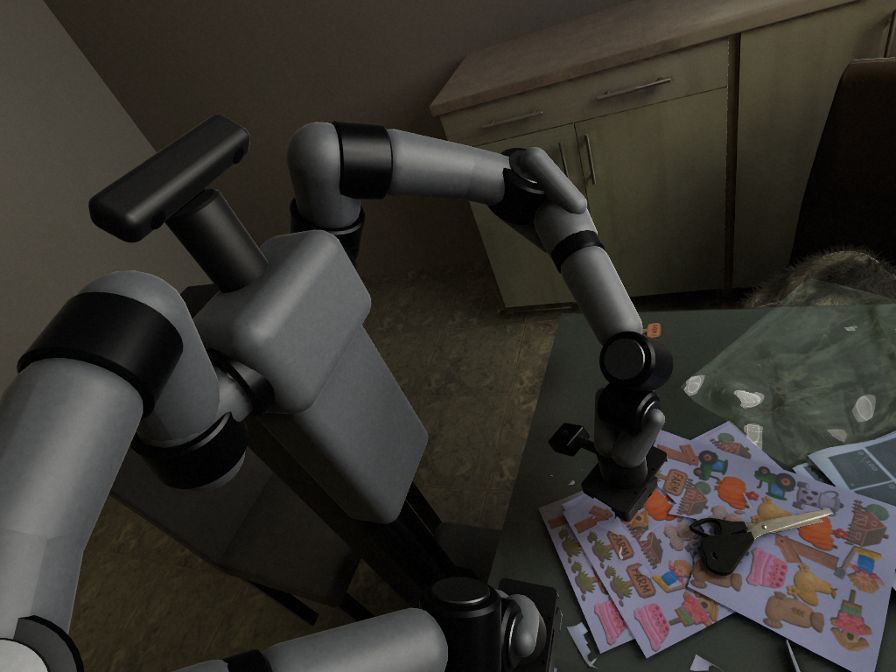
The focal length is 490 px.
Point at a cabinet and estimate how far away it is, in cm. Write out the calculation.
Pixel: (680, 67)
Opposite edges: (447, 137), (727, 61)
Apparent size = sqrt((727 - 447)^2 + (137 - 61)^2) = 290 px
Actual size ≈ 85.0 cm
Distance = focal length * actual size / apparent size = 490 * 85.0 / 290 = 143.6 cm
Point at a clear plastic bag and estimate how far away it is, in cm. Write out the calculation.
Pixel: (815, 339)
Opposite edges: (764, 315), (869, 440)
Apparent size = sqrt((869 - 764)^2 + (440 - 315)^2) = 163 px
Actual size ≈ 26.7 cm
Distance = focal length * actual size / apparent size = 490 * 26.7 / 163 = 80.3 cm
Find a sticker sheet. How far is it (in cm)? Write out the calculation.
Pixel: (669, 599)
Opposite edges: (604, 586), (697, 534)
Apparent size = sqrt((697 - 604)^2 + (586 - 534)^2) = 107 px
Actual size ≈ 14.3 cm
Distance = focal length * actual size / apparent size = 490 * 14.3 / 107 = 65.5 cm
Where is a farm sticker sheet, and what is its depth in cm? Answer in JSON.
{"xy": [816, 601], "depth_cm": 56.4}
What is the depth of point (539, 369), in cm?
203.9
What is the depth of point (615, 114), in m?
1.516
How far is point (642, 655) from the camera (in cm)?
58.9
